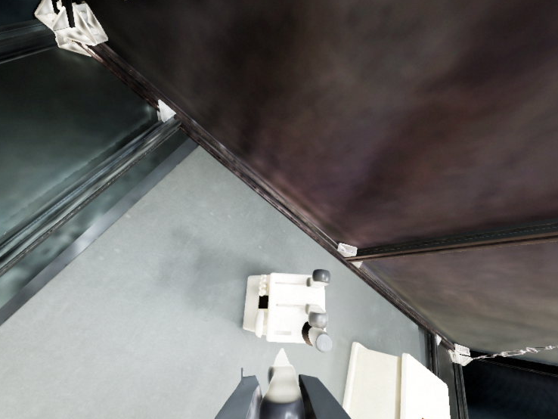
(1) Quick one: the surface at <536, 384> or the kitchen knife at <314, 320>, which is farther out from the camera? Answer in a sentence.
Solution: The surface at <536, 384> is further away.
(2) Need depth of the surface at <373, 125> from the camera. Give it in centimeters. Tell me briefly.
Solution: Looks like 24.3 cm.
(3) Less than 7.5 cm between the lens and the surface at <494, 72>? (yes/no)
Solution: No
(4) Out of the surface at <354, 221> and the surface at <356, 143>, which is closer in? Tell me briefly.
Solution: The surface at <356, 143>, it seems.
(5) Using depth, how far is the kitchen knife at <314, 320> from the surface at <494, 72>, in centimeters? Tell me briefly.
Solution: roughly 26.5 cm
